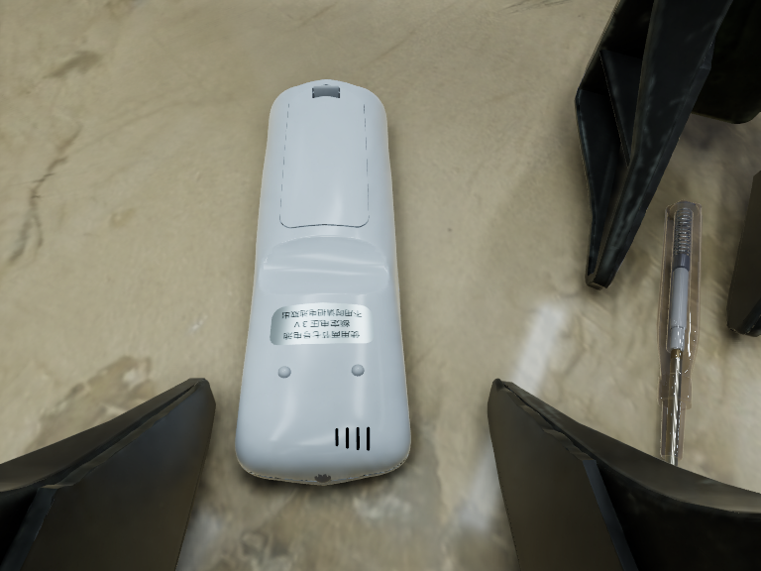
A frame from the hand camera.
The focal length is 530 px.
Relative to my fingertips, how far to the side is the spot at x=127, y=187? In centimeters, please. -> left 8.2 centimeters
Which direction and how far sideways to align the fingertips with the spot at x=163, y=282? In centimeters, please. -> left 6.1 centimeters
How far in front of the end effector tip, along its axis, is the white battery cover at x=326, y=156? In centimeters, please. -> 7.1 centimeters
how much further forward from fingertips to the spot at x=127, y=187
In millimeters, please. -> 81 millimeters
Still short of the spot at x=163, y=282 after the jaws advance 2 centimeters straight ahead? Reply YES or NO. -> YES
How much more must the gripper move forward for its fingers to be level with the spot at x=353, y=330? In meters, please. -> 0.009 meters
